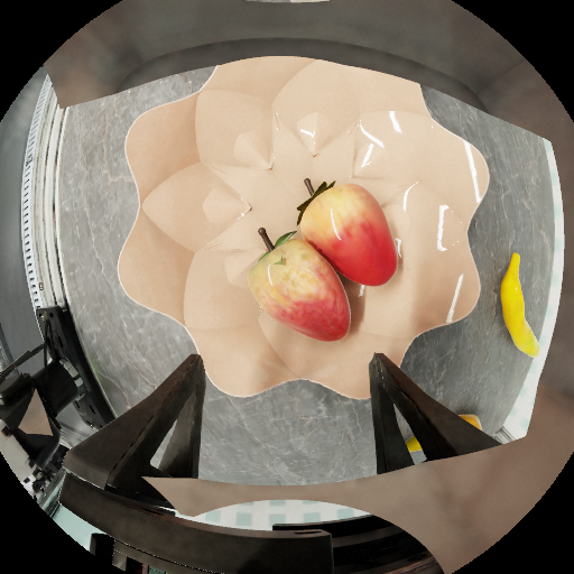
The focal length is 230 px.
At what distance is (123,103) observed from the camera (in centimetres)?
14.2

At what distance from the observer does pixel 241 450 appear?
0.789 feet

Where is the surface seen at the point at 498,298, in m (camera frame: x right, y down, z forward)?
(0.259, 0.014, 0.194)

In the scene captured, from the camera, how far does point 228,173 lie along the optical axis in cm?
15.1

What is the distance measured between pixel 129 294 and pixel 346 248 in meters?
0.13

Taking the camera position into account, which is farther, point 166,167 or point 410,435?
point 410,435

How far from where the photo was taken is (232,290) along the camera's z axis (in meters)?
0.16

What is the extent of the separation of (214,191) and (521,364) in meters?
0.51

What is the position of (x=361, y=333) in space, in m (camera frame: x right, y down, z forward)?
(0.056, 0.035, 0.162)

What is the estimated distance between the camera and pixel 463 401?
0.23m

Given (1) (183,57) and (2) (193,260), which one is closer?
(1) (183,57)

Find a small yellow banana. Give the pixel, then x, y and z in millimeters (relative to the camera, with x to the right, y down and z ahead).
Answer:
(515, 324), at (275, 45, 173)

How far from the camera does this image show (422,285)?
0.15 m

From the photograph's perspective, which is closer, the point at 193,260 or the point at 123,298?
the point at 193,260

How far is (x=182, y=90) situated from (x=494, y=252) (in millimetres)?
371

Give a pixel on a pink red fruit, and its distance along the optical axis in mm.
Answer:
[280, 275], 120 mm

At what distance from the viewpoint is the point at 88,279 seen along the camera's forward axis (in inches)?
7.33

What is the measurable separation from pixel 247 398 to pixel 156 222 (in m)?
0.19

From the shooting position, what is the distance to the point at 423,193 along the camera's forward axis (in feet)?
0.47
